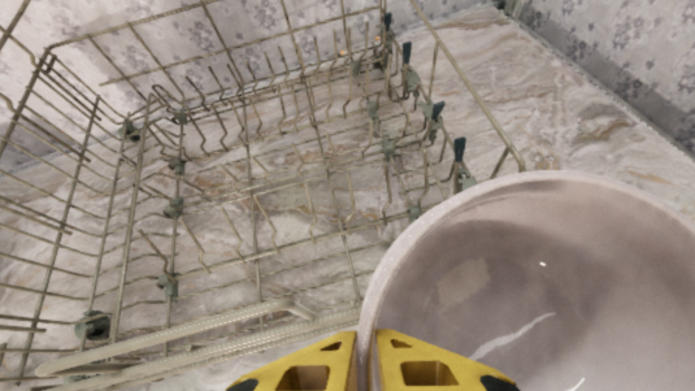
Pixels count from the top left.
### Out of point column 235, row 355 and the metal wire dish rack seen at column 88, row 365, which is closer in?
The metal wire dish rack seen at column 88, row 365

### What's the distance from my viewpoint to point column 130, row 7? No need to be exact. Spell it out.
Forty-three centimetres

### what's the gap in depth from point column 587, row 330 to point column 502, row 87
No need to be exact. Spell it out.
Thirty-six centimetres

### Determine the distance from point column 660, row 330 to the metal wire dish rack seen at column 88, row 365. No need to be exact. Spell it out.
Twenty-seven centimetres

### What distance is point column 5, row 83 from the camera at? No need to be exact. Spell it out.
Forty-five centimetres

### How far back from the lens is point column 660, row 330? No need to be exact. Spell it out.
Ten centimetres

